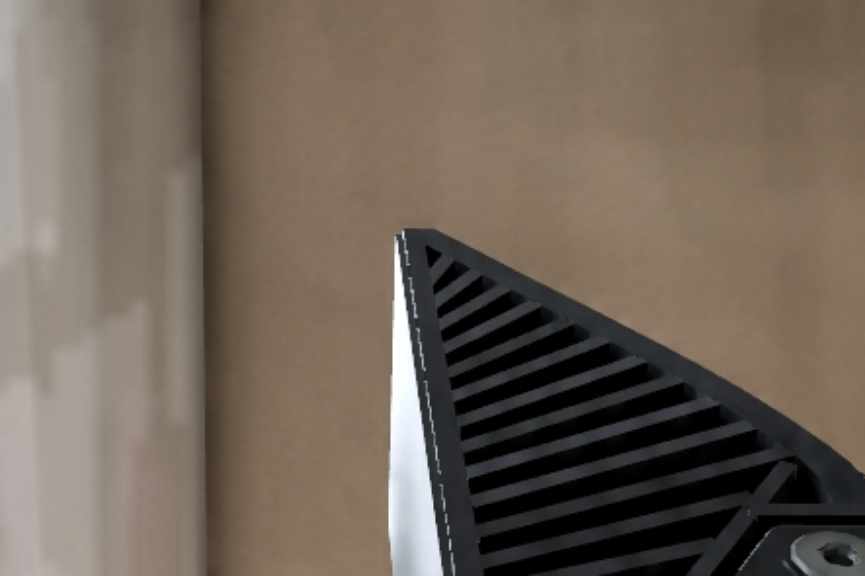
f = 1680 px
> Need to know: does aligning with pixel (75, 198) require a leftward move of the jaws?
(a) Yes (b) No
(a)
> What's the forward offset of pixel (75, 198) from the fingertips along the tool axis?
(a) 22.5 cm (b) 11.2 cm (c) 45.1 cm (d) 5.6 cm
(d)
